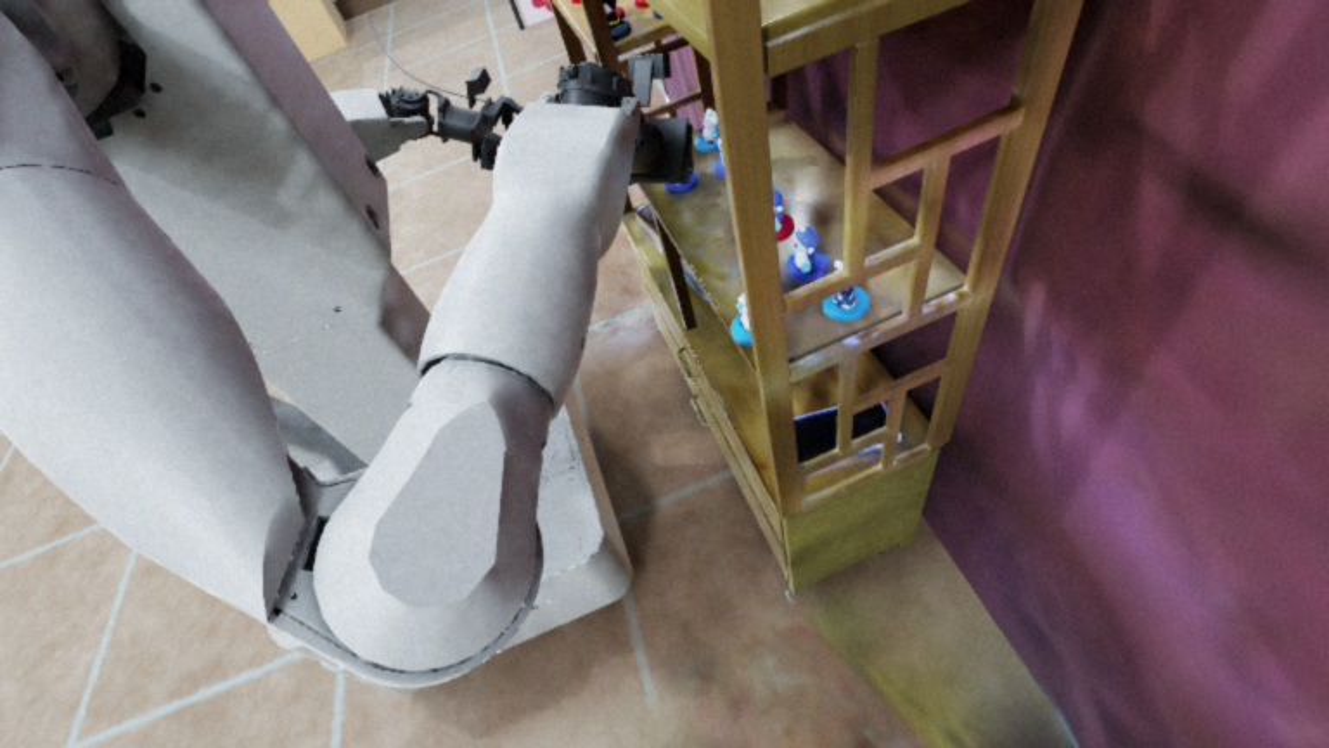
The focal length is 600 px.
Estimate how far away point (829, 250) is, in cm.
65.8
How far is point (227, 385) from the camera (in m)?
0.30
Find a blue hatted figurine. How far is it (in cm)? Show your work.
Position in the image: (807, 241)
Edges: (807, 227), (807, 280)
Span in pixels = 280 - 227 = 53 px
Real span: about 5.5 cm
Distance from the camera = focal length * real span / span in pixels = 600 * 5.5 / 53 = 62.3 cm
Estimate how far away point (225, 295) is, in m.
0.63
